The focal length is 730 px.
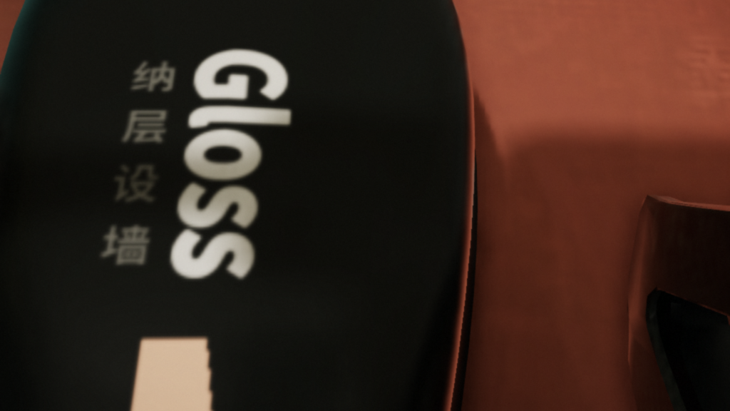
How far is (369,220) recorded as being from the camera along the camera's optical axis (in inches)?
2.58

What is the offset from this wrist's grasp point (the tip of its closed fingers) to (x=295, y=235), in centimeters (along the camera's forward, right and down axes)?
(-2.0, 0.0, -0.3)

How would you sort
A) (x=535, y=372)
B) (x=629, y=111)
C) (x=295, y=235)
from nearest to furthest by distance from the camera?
(x=295, y=235)
(x=535, y=372)
(x=629, y=111)

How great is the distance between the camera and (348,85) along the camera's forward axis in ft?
0.237

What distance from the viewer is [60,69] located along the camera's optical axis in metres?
0.072

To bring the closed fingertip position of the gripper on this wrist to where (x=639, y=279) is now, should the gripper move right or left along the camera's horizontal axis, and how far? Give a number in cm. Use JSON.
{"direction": "right", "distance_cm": 3.7}

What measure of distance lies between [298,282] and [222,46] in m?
0.027

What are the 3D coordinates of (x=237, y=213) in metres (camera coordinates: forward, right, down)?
(0.064, -0.011, 0.001)

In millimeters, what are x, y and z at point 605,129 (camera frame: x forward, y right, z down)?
(115, 38, -12)

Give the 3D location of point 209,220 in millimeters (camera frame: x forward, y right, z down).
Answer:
(64, -13, 1)

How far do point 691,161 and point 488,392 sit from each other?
5.0 centimetres

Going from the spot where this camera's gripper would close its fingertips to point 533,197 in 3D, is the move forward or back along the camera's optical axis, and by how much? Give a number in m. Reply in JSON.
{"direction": "forward", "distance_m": 0.025}

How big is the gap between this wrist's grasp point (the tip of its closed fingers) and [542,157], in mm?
46

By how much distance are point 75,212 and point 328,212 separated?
0.022 m

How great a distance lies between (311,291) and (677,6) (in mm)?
99

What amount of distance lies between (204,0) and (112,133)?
18mm

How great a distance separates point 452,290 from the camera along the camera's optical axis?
0.066 metres

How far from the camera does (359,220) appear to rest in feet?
0.214

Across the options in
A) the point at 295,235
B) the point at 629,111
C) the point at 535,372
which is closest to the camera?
the point at 295,235

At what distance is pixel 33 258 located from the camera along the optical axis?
0.062 metres

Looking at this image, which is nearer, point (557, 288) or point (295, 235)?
point (295, 235)

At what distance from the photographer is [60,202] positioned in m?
0.065

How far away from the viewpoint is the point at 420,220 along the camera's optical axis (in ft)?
0.219

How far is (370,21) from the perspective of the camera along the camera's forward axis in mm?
77

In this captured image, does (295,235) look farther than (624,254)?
No

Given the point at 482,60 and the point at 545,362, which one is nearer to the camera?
the point at 545,362
